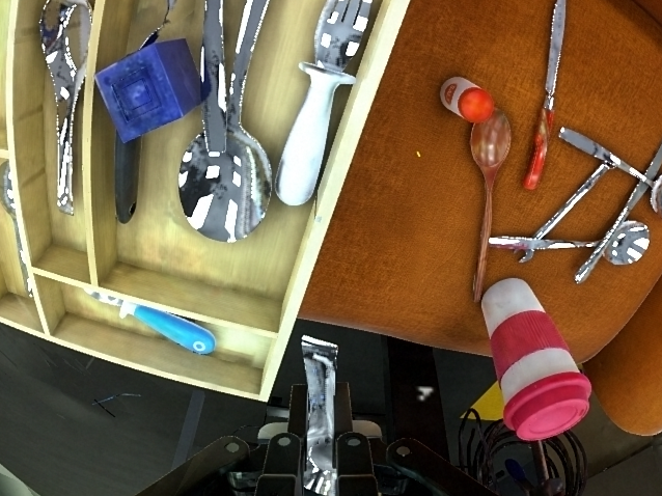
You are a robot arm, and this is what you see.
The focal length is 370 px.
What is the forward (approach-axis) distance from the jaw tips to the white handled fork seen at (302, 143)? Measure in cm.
6.8 cm
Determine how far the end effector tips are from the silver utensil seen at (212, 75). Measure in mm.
176 mm
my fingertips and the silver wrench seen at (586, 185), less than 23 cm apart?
no
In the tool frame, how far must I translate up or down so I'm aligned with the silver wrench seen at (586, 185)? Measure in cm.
up: 10.7 cm
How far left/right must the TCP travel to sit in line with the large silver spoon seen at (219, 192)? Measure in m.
left: 0.066 m
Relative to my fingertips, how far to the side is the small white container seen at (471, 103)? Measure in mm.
right: 112 mm
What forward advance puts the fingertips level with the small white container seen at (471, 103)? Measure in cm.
12.9 cm
